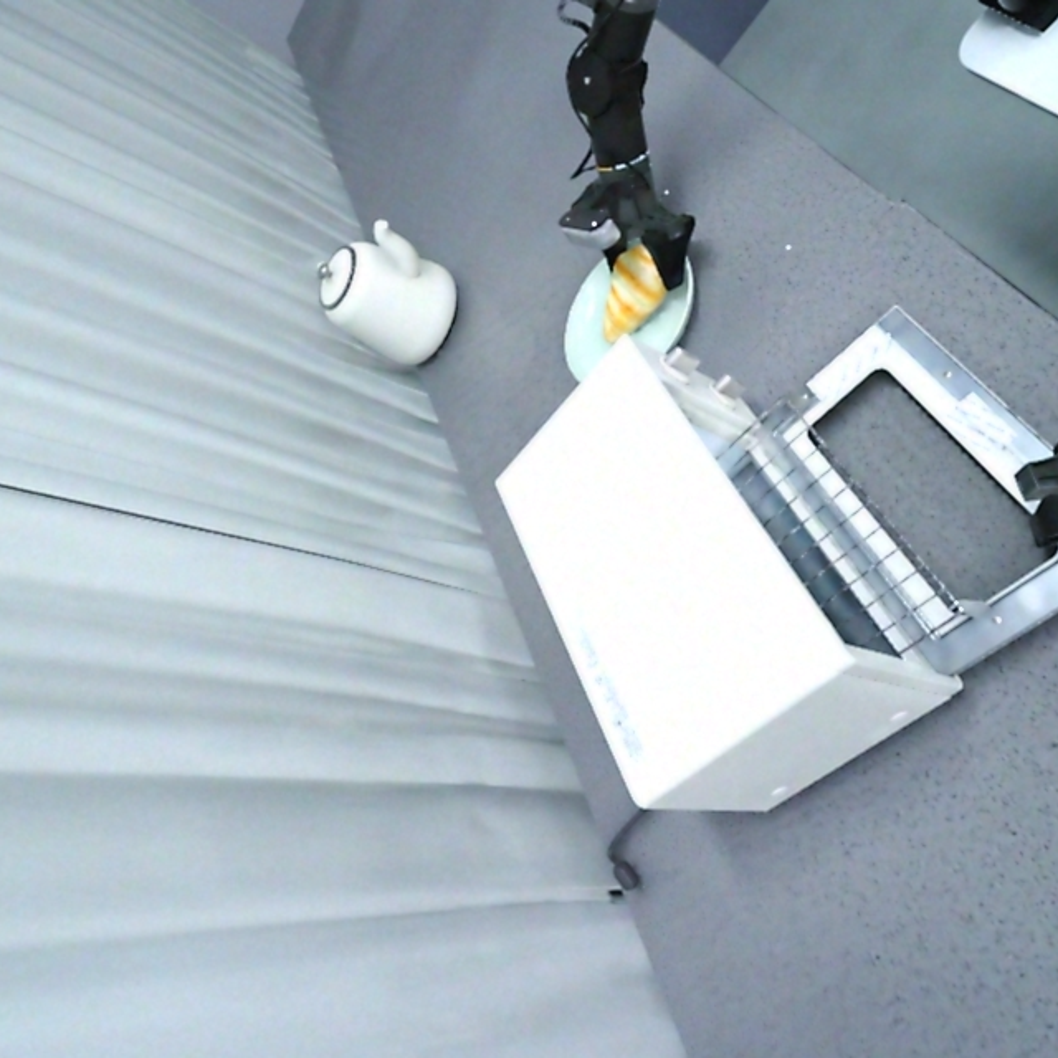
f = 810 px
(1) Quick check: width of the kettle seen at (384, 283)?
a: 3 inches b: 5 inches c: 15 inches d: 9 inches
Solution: d
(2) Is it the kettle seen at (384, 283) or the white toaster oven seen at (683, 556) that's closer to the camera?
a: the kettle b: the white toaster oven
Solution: b
